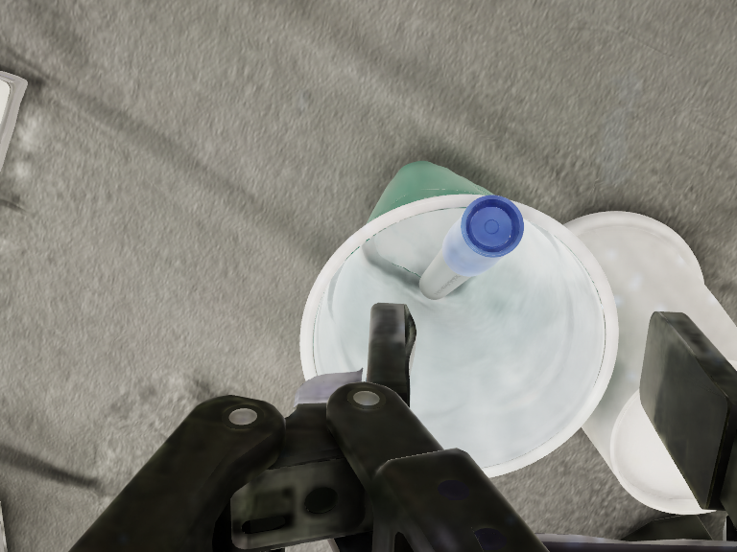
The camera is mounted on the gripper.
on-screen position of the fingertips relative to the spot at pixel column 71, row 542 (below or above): above
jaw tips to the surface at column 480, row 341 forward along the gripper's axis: 14 cm
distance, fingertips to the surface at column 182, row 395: 26 cm
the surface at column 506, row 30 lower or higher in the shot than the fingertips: higher
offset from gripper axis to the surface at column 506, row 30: right by 2 cm, then up by 5 cm
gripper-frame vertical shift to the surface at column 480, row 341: down by 7 cm
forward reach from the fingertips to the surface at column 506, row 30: 19 cm
